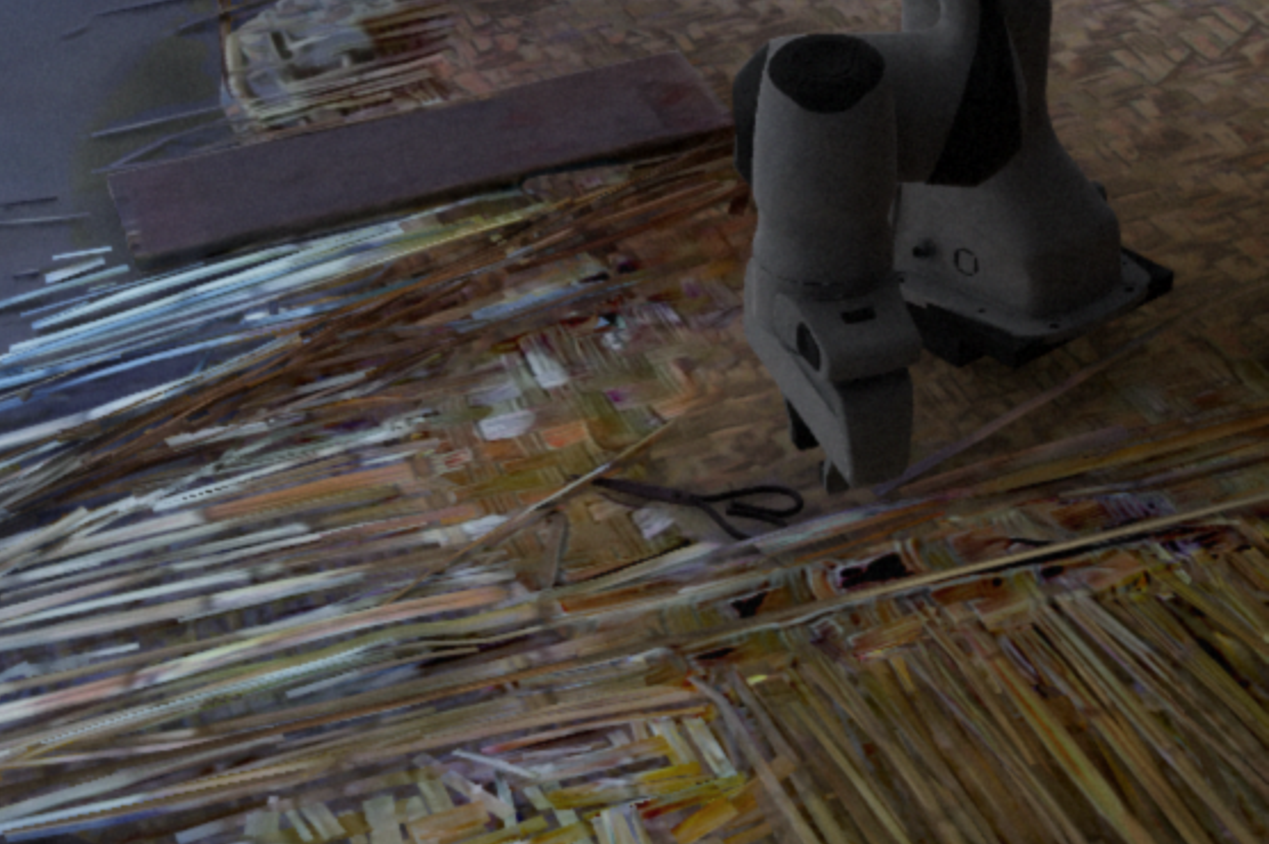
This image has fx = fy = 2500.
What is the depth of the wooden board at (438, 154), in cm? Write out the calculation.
True size ≈ 56.5 cm
Edge pixels: (121, 225), (713, 93)
Apparent size = √((713 − 121)² + (225 − 93)²) = 607 px
Depth = focal length × true size ÷ apparent size = 2500 × 56.5 ÷ 607 = 232.7 cm
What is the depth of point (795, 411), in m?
1.68
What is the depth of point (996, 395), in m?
1.95
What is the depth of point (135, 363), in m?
2.07
